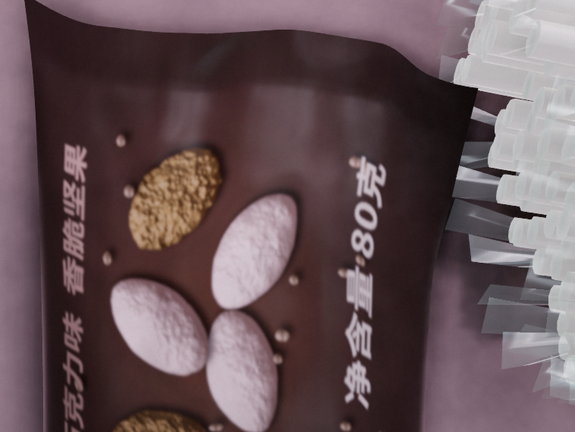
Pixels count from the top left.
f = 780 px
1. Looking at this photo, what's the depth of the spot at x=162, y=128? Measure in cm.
16.2 cm
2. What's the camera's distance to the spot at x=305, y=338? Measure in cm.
15.4 cm
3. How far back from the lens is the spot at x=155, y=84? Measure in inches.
6.5 in
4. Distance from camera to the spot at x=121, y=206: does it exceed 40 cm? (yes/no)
No
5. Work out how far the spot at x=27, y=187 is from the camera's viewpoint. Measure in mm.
179 mm
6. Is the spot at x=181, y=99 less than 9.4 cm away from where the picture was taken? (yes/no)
No
